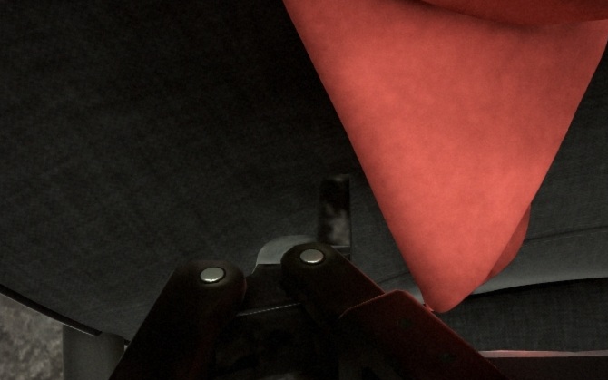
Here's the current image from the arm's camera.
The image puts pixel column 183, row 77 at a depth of 17.1 centimetres.
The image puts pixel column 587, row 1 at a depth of 9.6 centimetres.
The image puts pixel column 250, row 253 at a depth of 24.4 centimetres.
